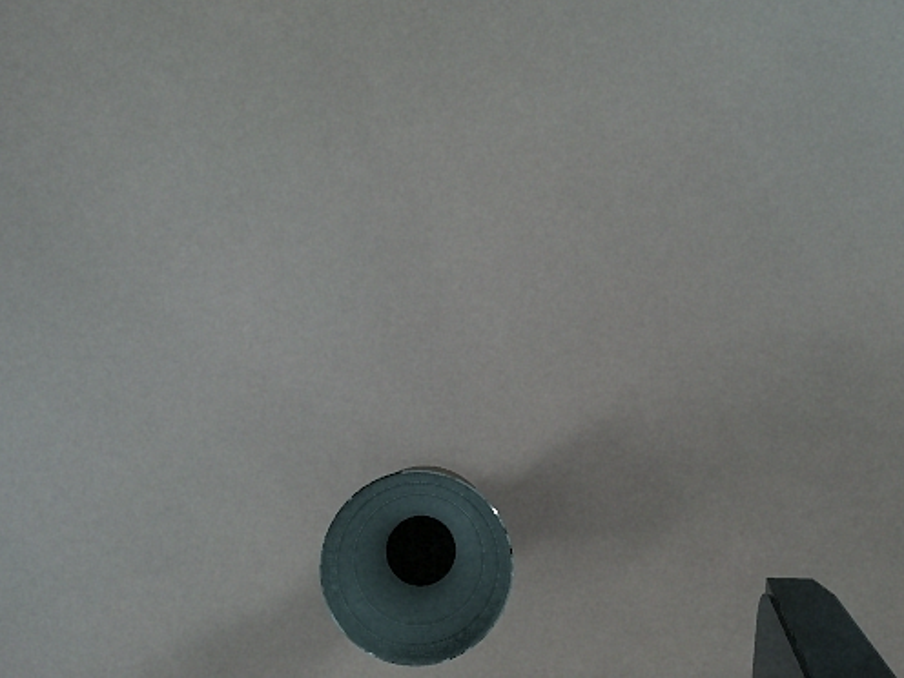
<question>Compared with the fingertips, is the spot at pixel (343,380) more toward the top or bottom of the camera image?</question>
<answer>Top</answer>
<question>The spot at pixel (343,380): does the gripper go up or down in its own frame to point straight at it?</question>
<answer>Down</answer>
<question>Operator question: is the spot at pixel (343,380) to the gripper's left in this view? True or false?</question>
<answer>True</answer>
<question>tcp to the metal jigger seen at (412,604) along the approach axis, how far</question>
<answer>0.173m</answer>
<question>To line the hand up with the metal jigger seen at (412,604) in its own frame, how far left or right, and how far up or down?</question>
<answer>Left 0.008m and down 0.089m</answer>
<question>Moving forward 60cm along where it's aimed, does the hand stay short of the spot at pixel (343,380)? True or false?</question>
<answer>False</answer>
